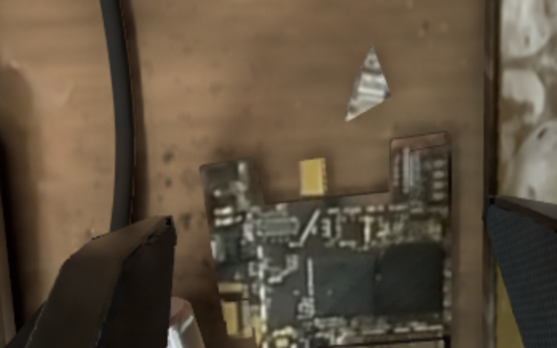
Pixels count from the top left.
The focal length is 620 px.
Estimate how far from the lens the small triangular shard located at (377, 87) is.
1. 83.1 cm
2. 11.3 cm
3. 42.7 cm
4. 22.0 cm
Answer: 2
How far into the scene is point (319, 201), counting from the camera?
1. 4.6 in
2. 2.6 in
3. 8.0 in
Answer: 1
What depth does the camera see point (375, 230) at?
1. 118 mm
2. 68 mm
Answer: 1
